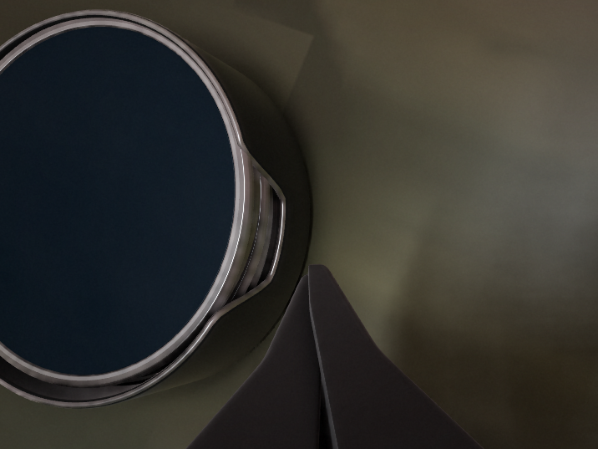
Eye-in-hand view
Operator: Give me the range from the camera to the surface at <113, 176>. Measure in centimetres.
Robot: 19.5 centimetres
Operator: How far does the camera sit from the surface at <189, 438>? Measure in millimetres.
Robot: 231 millimetres
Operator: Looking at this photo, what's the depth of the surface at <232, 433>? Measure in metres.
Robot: 0.075 metres
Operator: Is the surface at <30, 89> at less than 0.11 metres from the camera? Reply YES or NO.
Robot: NO
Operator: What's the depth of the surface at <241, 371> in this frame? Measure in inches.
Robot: 8.9 inches
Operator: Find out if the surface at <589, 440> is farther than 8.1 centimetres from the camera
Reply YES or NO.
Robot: YES
